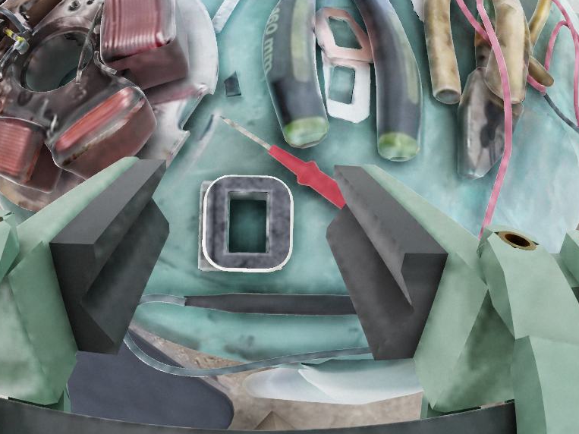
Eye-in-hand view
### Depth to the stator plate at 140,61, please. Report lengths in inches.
4.2 inches

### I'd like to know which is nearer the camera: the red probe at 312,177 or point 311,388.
the red probe at 312,177

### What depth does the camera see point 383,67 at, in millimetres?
141 millimetres

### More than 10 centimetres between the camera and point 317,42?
yep

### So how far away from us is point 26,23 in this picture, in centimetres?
10.4 centimetres

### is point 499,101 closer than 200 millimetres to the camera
yep

